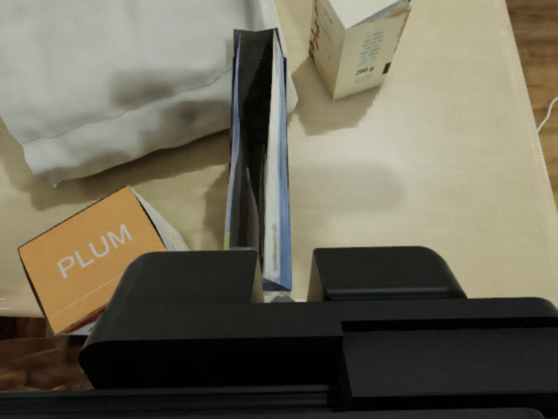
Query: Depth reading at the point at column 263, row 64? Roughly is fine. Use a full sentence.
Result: The point at column 263, row 64 has a depth from the camera of 29 cm.
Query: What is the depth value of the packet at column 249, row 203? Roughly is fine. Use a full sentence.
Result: The packet at column 249, row 203 appears at a camera distance of 28 cm.
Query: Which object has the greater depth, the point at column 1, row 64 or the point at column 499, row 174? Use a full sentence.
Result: Seen from the camera, of the point at column 1, row 64 and the point at column 499, row 174 the further one is the point at column 499, row 174.
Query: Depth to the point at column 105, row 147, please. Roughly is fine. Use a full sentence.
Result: Along the camera's viewing axis, the point at column 105, row 147 is 35 cm out.
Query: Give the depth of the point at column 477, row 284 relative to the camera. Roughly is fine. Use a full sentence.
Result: The z-distance from the camera to the point at column 477, row 284 is 35 cm.
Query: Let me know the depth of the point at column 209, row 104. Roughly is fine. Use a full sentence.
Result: In this image, the depth of the point at column 209, row 104 is roughly 34 cm.
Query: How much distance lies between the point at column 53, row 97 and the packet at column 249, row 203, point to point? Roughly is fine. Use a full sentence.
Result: In the real scene, the point at column 53, row 97 and the packet at column 249, row 203 are separated by 22 cm, point to point.
